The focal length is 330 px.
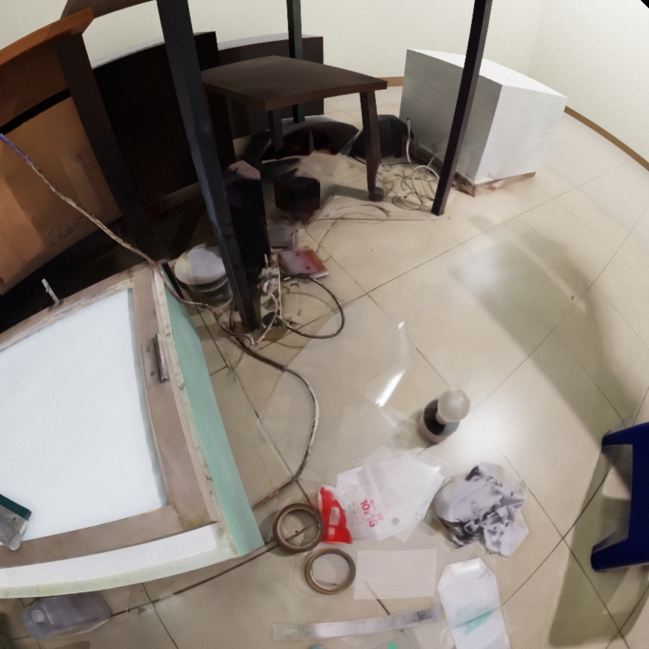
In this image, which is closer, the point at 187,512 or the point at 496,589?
the point at 187,512

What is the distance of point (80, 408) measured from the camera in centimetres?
43.3

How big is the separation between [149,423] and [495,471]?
2.217ft

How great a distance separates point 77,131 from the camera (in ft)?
1.417

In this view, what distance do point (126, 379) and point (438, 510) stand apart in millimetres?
620

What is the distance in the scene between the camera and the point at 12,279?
503 mm

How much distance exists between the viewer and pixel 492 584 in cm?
47.6

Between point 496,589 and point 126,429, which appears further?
point 496,589

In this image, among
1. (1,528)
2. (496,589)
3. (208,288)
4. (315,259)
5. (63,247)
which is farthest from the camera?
(315,259)

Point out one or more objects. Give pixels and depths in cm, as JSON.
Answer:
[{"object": "blue plastic stool", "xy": [647, 461], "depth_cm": 46.2}, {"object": "grey metal squeegee", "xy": [5, 510], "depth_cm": 28.7}, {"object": "crumpled grey rags", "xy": [463, 513], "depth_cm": 52.7}, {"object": "clear plastic sheet", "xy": [366, 342], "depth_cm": 79.9}]

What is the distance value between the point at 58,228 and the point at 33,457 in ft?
1.550

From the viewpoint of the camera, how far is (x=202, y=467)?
404mm

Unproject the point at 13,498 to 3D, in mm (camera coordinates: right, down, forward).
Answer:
(-526, 291, 324)

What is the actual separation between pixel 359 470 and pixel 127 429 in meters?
0.452

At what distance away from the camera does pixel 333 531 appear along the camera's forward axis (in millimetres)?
541

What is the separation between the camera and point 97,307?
0.554 meters

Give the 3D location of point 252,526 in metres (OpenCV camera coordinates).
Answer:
(-0.126, 0.367, 0.512)

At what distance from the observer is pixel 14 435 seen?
388 mm
